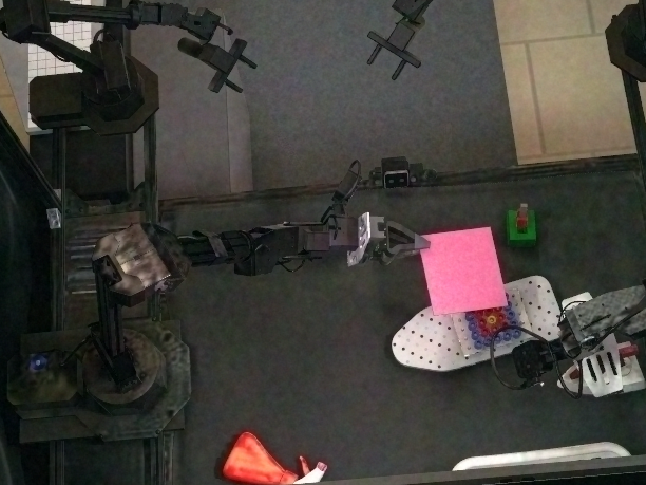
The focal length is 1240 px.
Give the depth of the white toy ironing board at 431,334 relative to the camera. In feet, please. Return JSON.
=> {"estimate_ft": 6.7}
Figure out whether point 344,369 or point 258,34 is nearer the camera. Return JSON.
=> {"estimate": "point 344,369"}
So how far away from us is the pink rectangular sheet at 457,290 in this picture, in feet? Return JSON.
=> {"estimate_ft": 6.3}
How far is the pink rectangular sheet at 457,290 located from the white toy ironing board at 431,334, in feet? Return JSON.
=> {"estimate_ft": 0.4}
What is the direct line distance between point 258,34 and point 344,369, in feet? Return JSON.
=> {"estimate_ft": 4.4}
